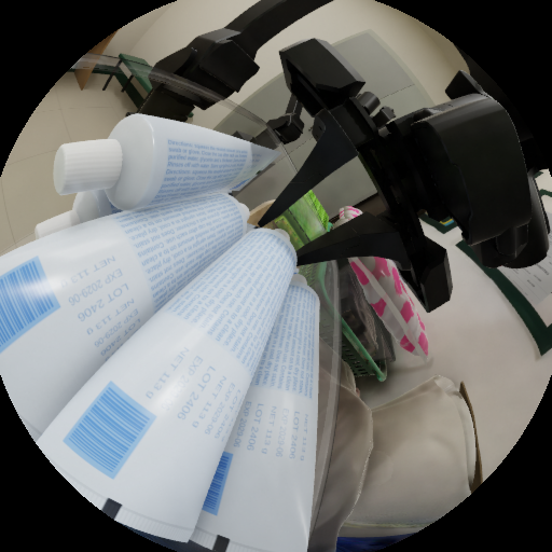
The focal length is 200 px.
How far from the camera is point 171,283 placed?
0.068 meters

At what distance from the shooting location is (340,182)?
0.952 metres

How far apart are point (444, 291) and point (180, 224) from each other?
15.3 cm

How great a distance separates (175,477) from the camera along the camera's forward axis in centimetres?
3.2

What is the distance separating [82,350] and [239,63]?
0.253 meters

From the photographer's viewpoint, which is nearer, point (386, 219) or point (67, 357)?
point (67, 357)

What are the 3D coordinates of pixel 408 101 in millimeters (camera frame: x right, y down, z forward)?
(688, -907, 604)

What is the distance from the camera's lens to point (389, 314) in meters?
0.219

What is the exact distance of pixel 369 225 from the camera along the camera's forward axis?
0.115 metres

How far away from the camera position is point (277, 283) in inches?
3.49

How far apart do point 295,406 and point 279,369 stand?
0.017 meters

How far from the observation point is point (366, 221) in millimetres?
124

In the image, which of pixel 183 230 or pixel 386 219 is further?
pixel 386 219

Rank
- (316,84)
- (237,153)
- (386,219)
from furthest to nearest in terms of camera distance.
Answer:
(386,219) > (237,153) > (316,84)

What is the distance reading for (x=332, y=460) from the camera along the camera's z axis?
0.084 meters

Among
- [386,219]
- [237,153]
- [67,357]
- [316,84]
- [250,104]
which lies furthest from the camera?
[250,104]

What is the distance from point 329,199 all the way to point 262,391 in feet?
3.581

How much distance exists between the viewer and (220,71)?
0.120 meters

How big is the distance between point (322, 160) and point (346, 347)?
0.812 feet

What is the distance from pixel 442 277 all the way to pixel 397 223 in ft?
0.149

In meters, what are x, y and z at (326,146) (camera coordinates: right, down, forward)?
(0.025, -0.064, 0.083)

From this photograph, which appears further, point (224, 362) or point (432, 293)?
point (432, 293)

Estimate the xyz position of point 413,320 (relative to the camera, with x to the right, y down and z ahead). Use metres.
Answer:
(0.176, 0.057, 0.212)
